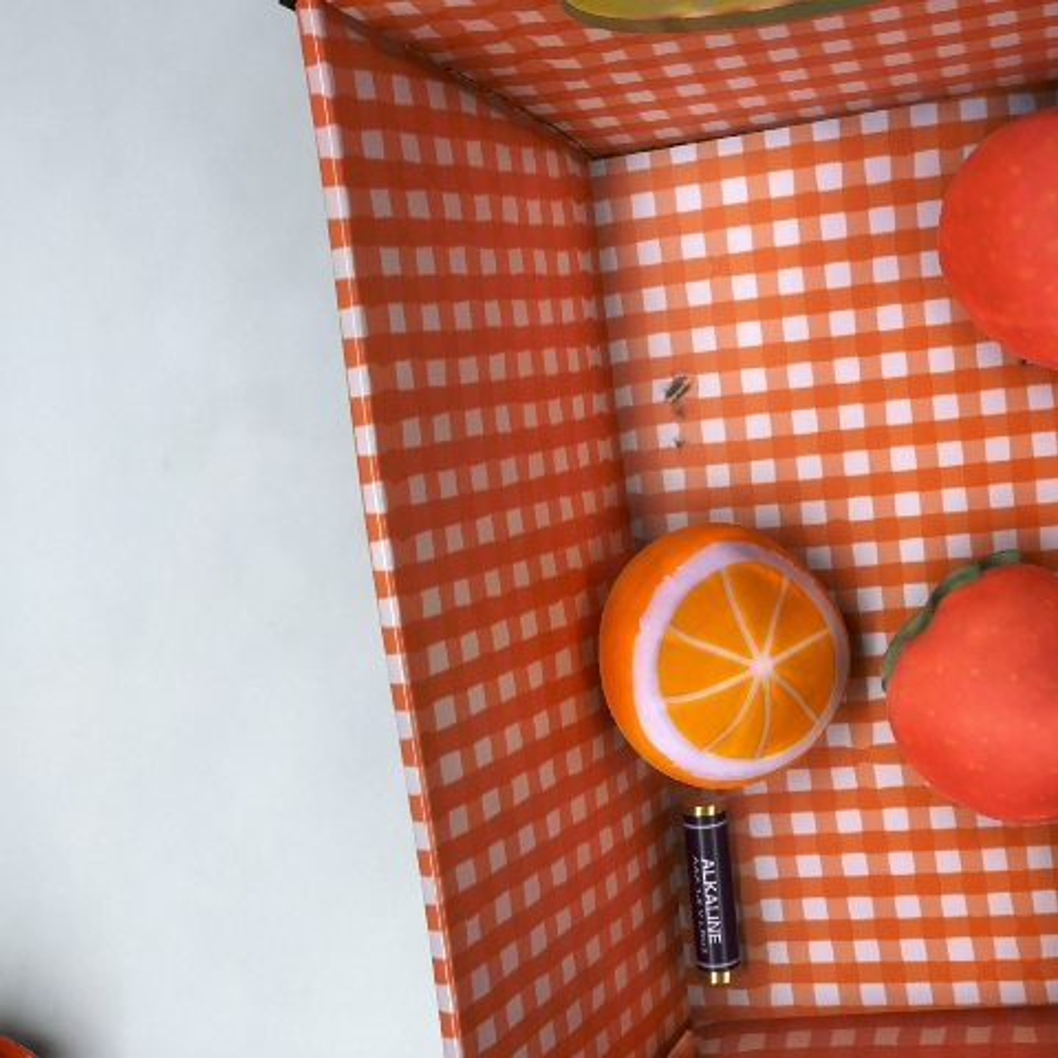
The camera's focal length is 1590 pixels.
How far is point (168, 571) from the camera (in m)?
0.41
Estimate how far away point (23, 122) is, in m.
0.40
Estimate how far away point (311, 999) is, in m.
0.42
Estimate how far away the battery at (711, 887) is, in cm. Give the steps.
Physical span ~ 4.5 cm
Opposite edges: (703, 796), (720, 984)
Span in pixels = sqrt((720 - 703)**2 + (984 - 796)**2) = 189 px
Distance from the camera = focal length * physical span / span in pixels = 1590 * 4.5 / 189 = 37.9 cm
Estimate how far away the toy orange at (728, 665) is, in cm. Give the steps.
Physical span ~ 5.7 cm
Opposite edges: (627, 564), (810, 747)
Span in pixels = sqrt((810 - 627)**2 + (747 - 564)**2) = 259 px
Distance from the camera = focal length * physical span / span in pixels = 1590 * 5.7 / 259 = 35.0 cm
